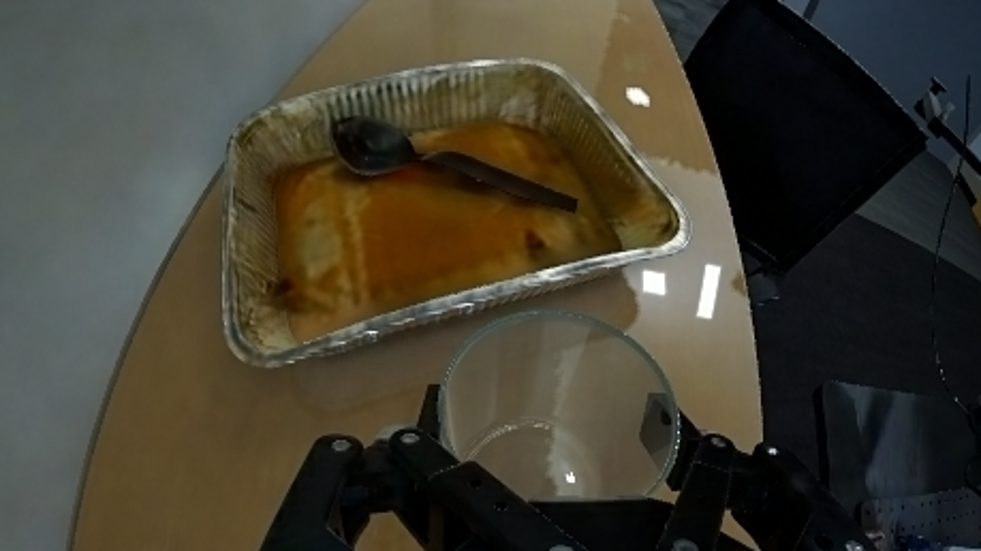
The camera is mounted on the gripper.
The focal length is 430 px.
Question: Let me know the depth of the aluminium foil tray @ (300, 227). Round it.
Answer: 13 inches.

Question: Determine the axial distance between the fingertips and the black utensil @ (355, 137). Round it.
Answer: About 10 inches.

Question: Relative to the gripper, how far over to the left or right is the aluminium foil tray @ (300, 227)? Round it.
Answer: It's 7 inches to the left.

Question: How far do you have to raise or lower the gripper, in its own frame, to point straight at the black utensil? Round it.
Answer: Offset is 6 inches up.

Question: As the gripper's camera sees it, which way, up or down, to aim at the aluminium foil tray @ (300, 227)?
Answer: Direction: up.

